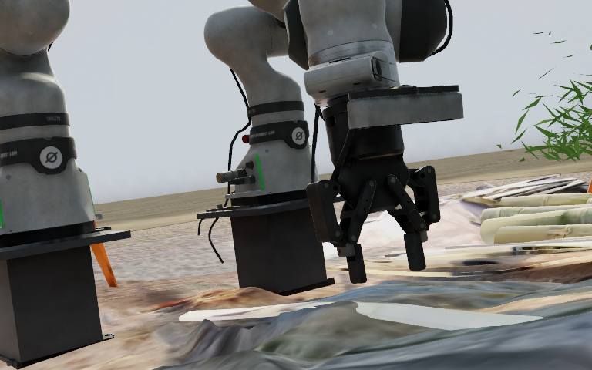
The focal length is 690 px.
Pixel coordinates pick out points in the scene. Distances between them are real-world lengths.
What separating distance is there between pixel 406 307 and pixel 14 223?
650 mm

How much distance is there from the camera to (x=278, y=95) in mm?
1379

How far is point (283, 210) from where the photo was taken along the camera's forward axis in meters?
1.329

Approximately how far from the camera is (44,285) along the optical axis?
1.088 meters

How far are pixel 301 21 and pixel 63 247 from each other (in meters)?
0.554

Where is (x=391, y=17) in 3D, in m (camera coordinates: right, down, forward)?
(0.104, -0.183, 0.757)

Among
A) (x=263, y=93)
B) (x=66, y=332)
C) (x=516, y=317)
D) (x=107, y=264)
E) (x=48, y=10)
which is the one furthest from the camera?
(x=107, y=264)

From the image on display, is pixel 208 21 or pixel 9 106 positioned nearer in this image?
pixel 9 106

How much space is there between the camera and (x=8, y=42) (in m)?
1.065

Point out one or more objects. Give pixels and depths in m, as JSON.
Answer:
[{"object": "pale strip", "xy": [405, 316], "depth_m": 0.673}]

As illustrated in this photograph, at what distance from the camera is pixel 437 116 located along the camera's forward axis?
2.088 feet

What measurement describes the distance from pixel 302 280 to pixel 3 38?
71.4cm

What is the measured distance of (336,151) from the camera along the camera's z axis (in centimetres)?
68.7

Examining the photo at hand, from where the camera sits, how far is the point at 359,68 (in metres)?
0.620

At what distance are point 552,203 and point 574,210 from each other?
586 millimetres

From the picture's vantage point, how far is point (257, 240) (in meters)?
1.406

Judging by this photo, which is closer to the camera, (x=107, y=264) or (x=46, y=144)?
(x=46, y=144)

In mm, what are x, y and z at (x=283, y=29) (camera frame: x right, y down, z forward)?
(-25, -306, 1367)
